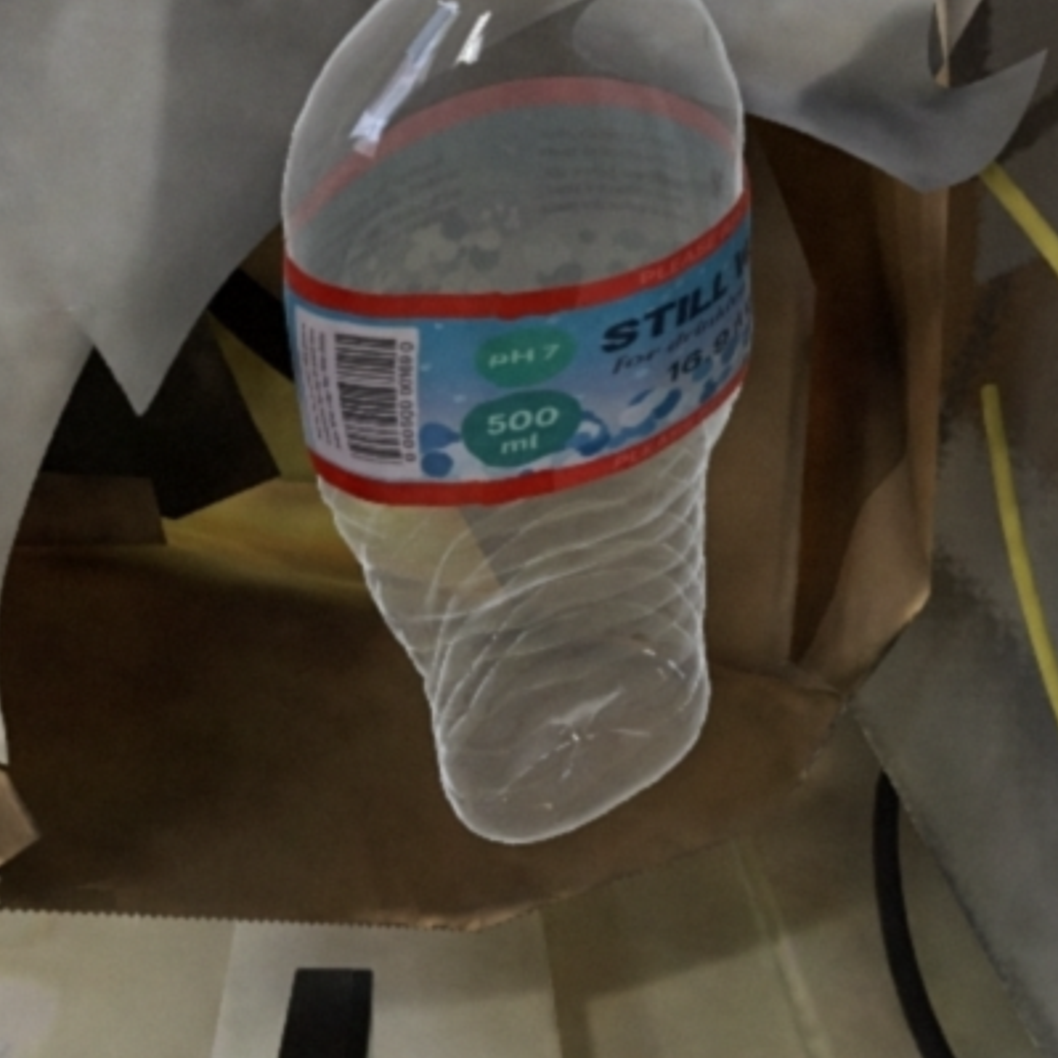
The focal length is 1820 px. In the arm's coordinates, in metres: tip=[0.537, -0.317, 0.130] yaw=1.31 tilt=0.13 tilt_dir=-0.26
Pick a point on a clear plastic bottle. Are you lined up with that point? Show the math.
Clear plastic bottle: at (608, 263)
Going straight down, the gripper lands at: (601, 518)
Error right in the image ~ -0.003 m
Error up in the image ~ 0.047 m
Image right, in the arm's axes = (cos(yaw), sin(yaw)) = (cos(1.31), sin(1.31)) = (0.258, 0.966)
Image up, in the arm's axes = (-sin(yaw), cos(yaw)) = (-0.966, 0.258)
Move = error right * image right + error up * image up = -0.003 * (0.258, 0.966) + 0.047 * (-0.966, 0.258) = (-0.046, 0.009) m
New position = tip + move = (0.537, -0.317) + (-0.046, 0.009) = (0.491, -0.308) m
Length of the move = sqrt((-0.046)**2 + 0.009**2) = 0.047 m
Lined up (within 0.02 m)? 0.047 >= 0.02, so no
